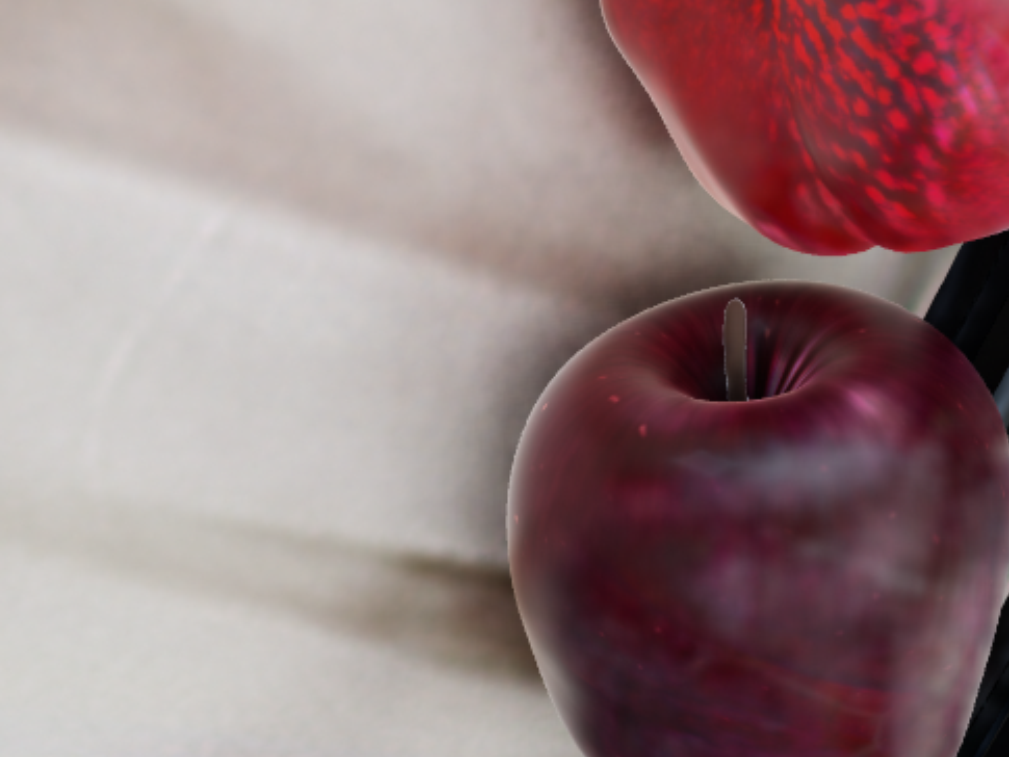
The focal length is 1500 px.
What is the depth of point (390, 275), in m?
0.206
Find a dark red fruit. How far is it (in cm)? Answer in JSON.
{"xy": [768, 496], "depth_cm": 17.6}
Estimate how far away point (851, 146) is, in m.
0.165
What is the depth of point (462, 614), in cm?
23.9
